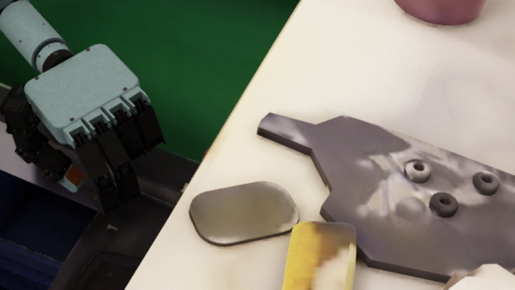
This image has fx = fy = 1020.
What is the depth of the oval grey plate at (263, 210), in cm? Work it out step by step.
Real size ≈ 5.4 cm
Opposite edges: (192, 224), (294, 203)
Size in the image = √((294 − 192)² + (224 − 203)²) = 104 px
Depth = focal length × real size ÷ size in the image = 1020 × 5.4 ÷ 104 = 53.0 cm
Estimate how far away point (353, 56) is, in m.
0.59
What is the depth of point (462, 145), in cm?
54.9
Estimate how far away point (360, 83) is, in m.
0.58
